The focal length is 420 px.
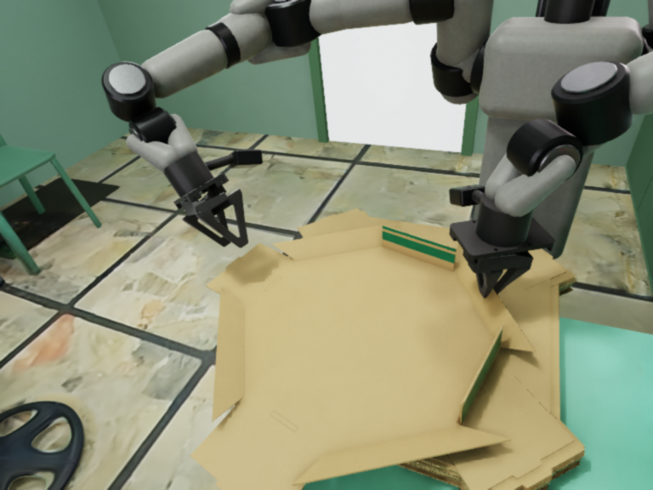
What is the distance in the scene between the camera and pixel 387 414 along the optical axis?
1.509ft

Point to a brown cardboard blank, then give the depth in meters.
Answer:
[331,327], 0.564 meters

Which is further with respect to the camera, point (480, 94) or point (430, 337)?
point (480, 94)

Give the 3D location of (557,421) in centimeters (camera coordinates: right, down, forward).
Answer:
(24.0, 18.4, 43.9)

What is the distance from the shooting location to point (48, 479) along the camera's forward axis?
1.17 m

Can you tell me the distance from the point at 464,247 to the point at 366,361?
7.08 inches

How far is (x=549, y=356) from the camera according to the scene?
49.9 cm

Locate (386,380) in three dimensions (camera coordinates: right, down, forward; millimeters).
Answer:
(70, 158, 493)

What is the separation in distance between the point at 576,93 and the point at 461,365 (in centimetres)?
31.1

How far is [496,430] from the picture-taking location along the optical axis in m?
0.44

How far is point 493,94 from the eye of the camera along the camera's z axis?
650mm

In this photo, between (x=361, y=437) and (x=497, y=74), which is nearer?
(x=361, y=437)

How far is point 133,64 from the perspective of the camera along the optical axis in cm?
57.8

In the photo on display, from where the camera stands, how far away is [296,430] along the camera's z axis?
0.46m

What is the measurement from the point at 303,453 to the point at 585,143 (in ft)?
1.38

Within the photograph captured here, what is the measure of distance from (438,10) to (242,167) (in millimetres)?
365

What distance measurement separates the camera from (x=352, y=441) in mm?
440

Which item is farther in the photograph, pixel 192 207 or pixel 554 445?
pixel 192 207
